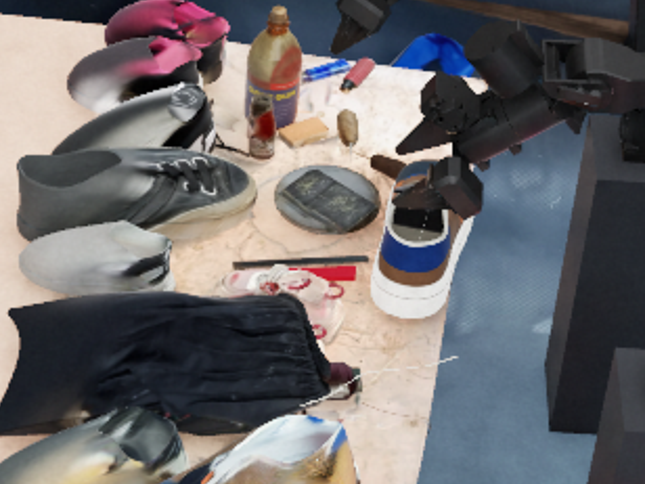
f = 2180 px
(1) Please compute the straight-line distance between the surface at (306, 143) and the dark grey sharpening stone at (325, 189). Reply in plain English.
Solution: Straight-line distance, the surface at (306, 143) to the dark grey sharpening stone at (325, 189): 0.12 m.
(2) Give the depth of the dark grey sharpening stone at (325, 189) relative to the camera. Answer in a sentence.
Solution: The dark grey sharpening stone at (325, 189) has a depth from the camera of 2.80 m.
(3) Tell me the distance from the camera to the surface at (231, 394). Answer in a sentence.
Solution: The distance between the lens and the surface at (231, 394) is 2.46 m.
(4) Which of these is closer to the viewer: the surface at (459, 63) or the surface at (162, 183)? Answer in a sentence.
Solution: Between the surface at (162, 183) and the surface at (459, 63), the nearer to the camera turns out to be the surface at (162, 183).
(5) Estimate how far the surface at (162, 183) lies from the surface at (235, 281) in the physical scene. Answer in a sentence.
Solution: The straight-line distance between the surface at (235, 281) and the surface at (162, 183) is 0.16 m.
